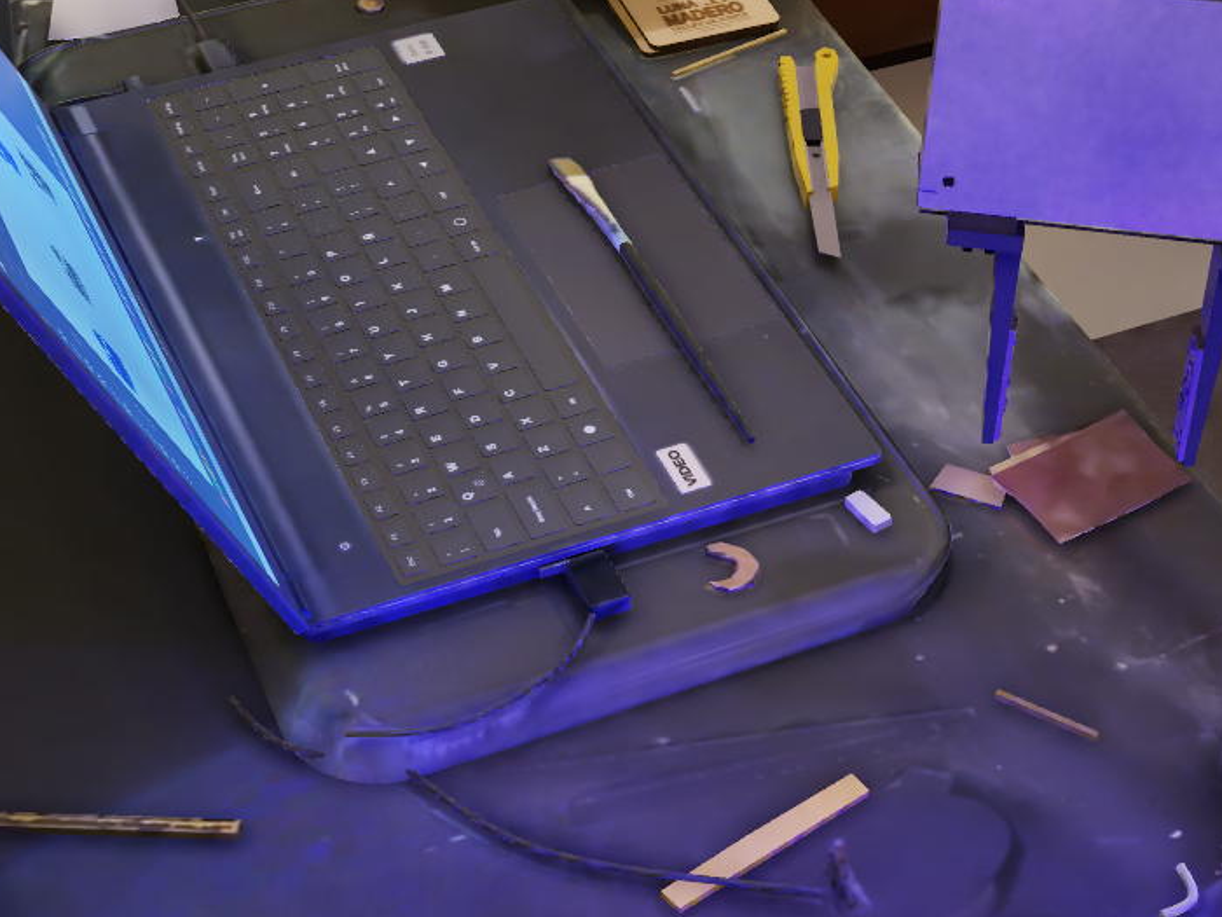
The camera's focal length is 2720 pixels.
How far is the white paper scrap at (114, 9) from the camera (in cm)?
129.5
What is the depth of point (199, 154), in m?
1.198
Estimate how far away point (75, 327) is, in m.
0.911
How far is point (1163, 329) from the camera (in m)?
1.908
